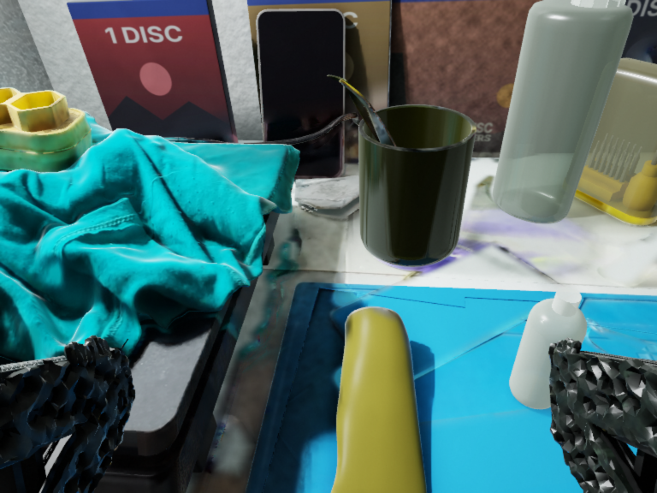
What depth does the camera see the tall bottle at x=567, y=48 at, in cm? 30.5 cm
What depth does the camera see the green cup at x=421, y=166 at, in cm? 29.3 cm
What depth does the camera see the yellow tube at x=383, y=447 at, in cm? 22.1 cm
